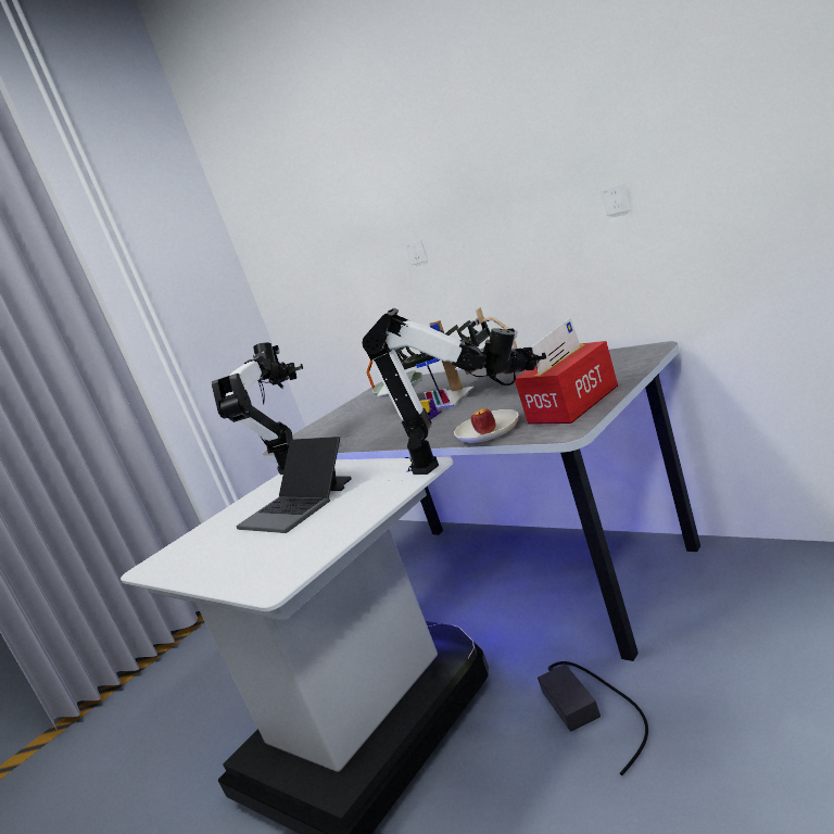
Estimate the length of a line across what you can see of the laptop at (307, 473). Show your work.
Physical span: about 32.5 cm
Endpoints: (271, 531), (331, 436)
Apparent span = sqrt((331 - 271)^2 + (531 - 436)^2) = 112 px
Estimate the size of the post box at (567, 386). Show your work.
Physical span: about 29.9 cm
Endpoints: (523, 409), (612, 365)
Apparent span = sqrt((612 - 523)^2 + (409 - 365)^2) = 99 px
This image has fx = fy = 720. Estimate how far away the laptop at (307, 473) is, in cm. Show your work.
Depth = focal length * physical span / apparent span = 720 * 32.5 / 112 = 208.9 cm
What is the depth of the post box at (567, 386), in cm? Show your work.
Depth = focal length * physical span / apparent span = 720 * 29.9 / 99 = 217.5 cm
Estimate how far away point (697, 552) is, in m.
2.515
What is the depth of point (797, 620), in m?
2.043
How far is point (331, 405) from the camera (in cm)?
355.8
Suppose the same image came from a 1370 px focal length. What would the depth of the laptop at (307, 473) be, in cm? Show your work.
Depth = focal length * physical span / apparent span = 1370 * 32.5 / 112 = 397.5 cm
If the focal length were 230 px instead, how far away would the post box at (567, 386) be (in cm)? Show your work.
Depth = focal length * physical span / apparent span = 230 * 29.9 / 99 = 69.5 cm
